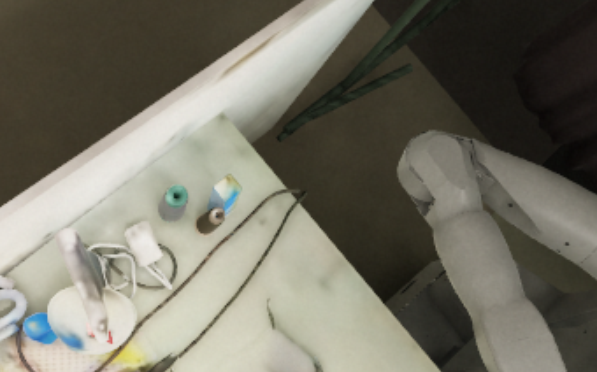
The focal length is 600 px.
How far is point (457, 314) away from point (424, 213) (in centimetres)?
80.8

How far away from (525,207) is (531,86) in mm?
931

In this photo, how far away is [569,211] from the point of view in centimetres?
102.7

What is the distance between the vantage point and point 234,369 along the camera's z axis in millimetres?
1058

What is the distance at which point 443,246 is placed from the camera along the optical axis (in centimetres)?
101.8

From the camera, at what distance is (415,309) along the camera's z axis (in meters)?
1.833

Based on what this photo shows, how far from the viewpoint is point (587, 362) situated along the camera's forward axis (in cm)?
124.6

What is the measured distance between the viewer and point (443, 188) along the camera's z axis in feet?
3.384

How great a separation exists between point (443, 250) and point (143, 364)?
54.9 centimetres

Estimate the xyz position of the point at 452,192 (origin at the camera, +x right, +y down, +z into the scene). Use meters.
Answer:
(0.249, 0.012, 1.026)

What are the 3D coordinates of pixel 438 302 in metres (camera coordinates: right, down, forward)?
(0.410, 0.353, 1.835)

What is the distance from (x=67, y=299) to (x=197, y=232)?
28.0 centimetres

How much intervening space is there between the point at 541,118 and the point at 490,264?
3.509 ft

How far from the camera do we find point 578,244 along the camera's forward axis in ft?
3.380

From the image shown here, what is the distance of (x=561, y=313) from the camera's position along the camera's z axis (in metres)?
1.636

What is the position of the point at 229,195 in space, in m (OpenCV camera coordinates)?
(-0.121, 0.017, 1.017)

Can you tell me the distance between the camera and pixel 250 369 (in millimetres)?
1062
